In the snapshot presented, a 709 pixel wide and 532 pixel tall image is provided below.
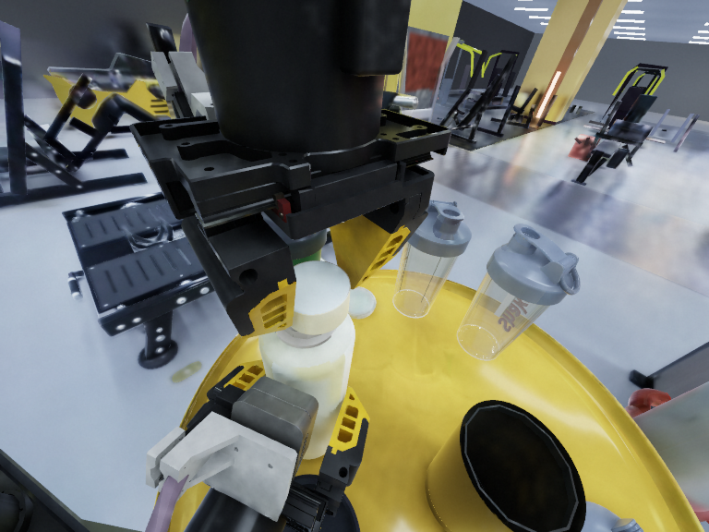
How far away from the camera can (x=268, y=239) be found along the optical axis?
8.7 cm

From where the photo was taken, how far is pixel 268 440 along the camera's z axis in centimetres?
13.0

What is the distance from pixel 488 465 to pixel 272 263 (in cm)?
33.7

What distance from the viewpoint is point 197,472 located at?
0.123 m

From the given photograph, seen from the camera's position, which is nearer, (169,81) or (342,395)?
(169,81)

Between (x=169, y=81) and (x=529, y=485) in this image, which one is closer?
(x=169, y=81)

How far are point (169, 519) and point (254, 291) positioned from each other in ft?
0.325

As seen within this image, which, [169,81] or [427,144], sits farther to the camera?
[169,81]

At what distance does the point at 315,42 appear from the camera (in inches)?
2.37

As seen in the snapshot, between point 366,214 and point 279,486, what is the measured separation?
14.3cm

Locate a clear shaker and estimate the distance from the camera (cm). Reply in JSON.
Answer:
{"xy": [417, 296], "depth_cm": 41.9}

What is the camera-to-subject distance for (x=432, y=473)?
25.9 cm

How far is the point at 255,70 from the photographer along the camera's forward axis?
63 millimetres

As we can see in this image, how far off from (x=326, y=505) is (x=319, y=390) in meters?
0.074

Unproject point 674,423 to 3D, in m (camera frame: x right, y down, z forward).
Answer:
(0.435, 0.214, 0.350)

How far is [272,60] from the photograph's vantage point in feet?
0.201

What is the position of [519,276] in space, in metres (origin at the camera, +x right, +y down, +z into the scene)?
(0.191, 0.012, 0.299)

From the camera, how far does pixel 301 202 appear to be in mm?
75
